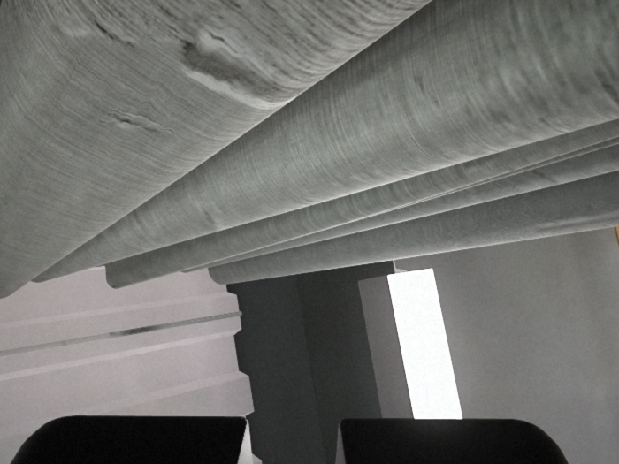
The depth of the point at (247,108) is 233 mm.
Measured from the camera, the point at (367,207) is 408 mm away.
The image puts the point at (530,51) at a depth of 178 mm.
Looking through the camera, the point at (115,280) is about 898 mm away.
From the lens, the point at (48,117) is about 290 mm away.
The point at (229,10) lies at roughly 183 mm from the camera.
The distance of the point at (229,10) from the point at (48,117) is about 155 mm.
